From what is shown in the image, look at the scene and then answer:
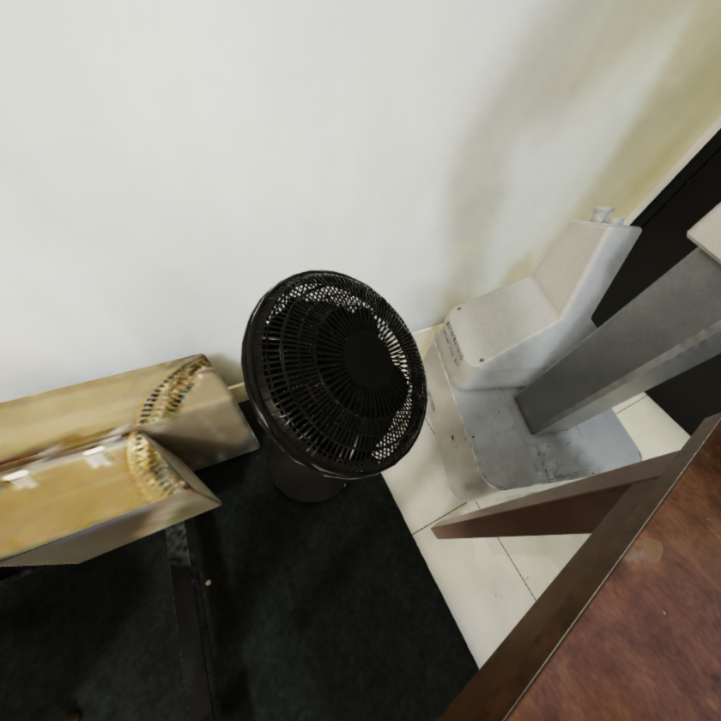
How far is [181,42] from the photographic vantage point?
35.9 cm

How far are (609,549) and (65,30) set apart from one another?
0.669 meters

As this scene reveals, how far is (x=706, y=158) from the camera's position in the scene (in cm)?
92.7

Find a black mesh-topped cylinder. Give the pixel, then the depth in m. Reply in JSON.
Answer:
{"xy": [330, 361], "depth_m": 0.410}

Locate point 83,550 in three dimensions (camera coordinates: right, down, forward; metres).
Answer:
(-0.523, 0.367, 0.521)

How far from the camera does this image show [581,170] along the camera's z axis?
81.4cm

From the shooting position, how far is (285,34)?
0.388 meters

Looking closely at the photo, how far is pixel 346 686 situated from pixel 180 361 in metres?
0.822

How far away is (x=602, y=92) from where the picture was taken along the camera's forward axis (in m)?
0.649

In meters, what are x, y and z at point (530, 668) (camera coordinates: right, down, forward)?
(0.084, 0.154, 0.125)

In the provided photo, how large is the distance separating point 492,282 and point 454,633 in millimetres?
1111

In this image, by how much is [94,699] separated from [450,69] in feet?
4.468

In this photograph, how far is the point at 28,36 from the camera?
1.039 ft

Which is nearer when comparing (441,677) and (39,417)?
(39,417)

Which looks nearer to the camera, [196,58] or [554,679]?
[554,679]

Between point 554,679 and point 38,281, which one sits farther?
point 38,281

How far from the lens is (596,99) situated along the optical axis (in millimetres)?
657

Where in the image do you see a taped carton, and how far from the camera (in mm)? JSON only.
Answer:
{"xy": [177, 387], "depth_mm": 599}

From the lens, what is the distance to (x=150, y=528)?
0.578m
